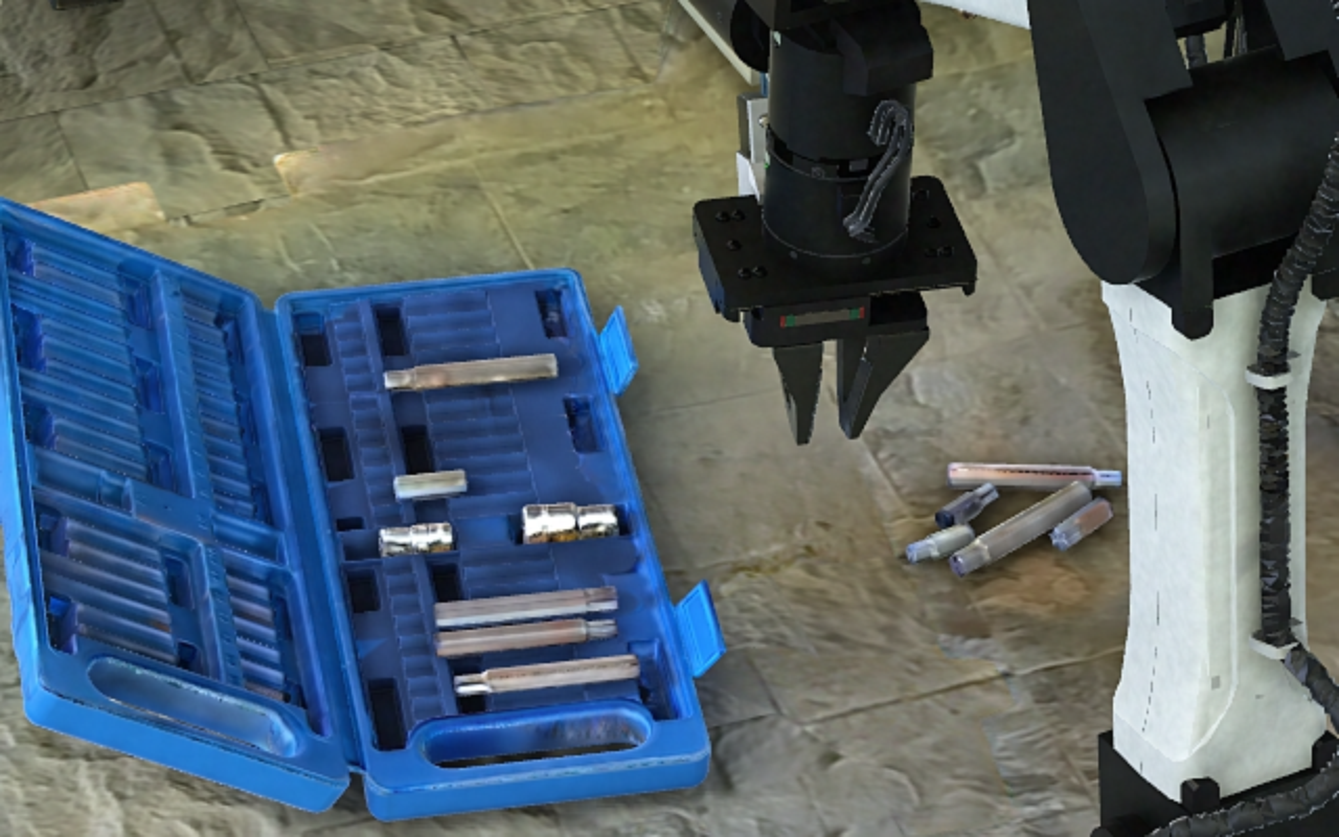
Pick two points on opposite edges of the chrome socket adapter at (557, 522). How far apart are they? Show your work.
Actual size: about 4.0 cm
Endpoints: (523, 524), (619, 519)
Size in the image = sqrt((619 - 523)^2 + (524 - 519)^2) = 96 px
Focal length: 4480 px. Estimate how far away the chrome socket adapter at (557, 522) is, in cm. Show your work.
Depth = focal length * actual size / size in the image = 4480 * 4.0 / 96 = 186.7 cm
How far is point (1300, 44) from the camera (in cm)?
145.3
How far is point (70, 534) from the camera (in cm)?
177.3
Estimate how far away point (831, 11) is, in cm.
167.3
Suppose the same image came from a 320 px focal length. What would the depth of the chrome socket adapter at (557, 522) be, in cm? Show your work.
Depth = focal length * actual size / size in the image = 320 * 4.0 / 96 = 13.3 cm
